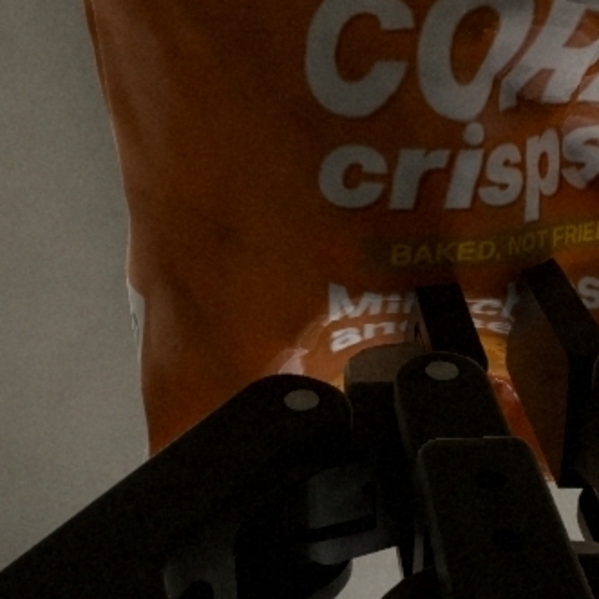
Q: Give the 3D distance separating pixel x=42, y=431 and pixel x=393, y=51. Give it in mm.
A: About 171 mm, straight-line.
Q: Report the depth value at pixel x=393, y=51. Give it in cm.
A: Looks like 14.8 cm.
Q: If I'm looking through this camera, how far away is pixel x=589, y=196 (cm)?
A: Roughly 17.2 cm from the viewpoint.
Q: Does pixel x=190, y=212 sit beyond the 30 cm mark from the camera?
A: no
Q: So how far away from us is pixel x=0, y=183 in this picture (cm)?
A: Its depth is about 24.7 cm.
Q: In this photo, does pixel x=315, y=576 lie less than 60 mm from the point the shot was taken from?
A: no
